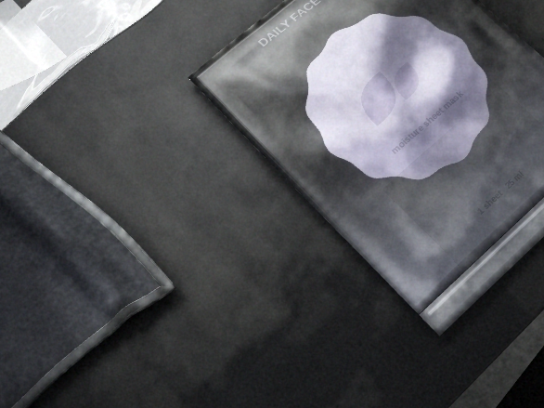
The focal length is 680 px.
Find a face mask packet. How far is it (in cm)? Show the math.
Position in the image: (457, 109)
Endpoints: (304, 197), (493, 14)
Size in the image = sqrt((493 - 304)^2 + (197 - 14)^2) = 263 px
True size ≈ 13.3 cm
Depth = focal length * true size / size in the image = 680 * 13.3 / 263 = 34.4 cm
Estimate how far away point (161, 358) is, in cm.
29.6
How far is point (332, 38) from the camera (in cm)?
33.1
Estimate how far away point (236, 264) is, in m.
0.307
